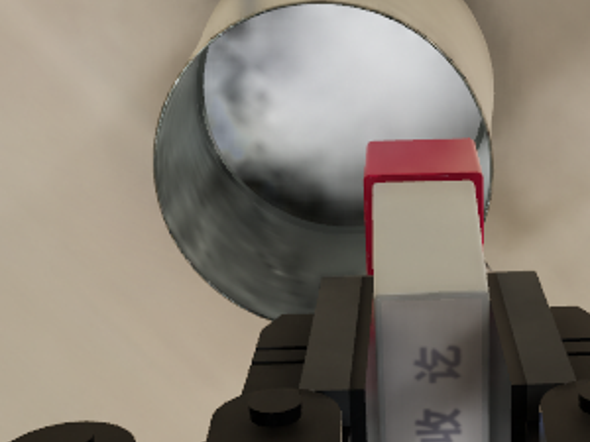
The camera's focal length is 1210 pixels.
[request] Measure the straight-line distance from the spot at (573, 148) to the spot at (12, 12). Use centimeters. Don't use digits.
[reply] Fourteen centimetres.
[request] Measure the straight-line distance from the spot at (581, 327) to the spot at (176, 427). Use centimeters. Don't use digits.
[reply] Twenty-one centimetres.
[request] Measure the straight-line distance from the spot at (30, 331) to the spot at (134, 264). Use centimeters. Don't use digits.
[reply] Three centimetres.
